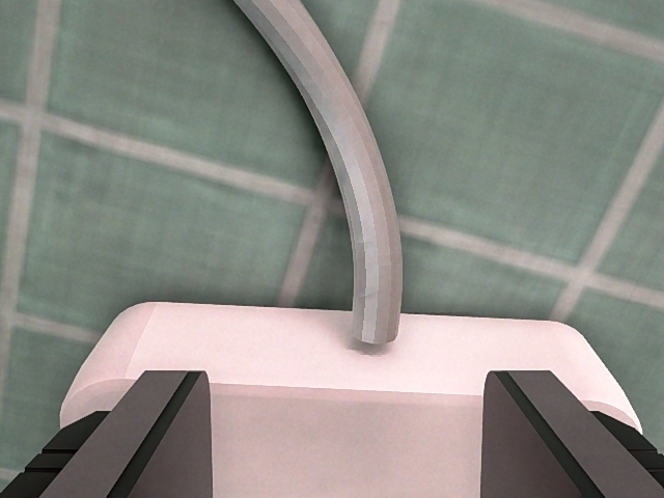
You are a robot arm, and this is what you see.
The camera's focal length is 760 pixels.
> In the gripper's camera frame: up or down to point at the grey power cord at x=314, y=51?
Up.
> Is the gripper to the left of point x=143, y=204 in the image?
No.
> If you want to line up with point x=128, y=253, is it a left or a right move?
Left.
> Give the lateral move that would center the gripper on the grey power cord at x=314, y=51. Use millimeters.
4 mm to the left.
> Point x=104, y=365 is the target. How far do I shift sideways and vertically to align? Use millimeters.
36 mm to the left, 2 mm up.
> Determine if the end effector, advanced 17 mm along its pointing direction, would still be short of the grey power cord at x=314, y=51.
Yes.
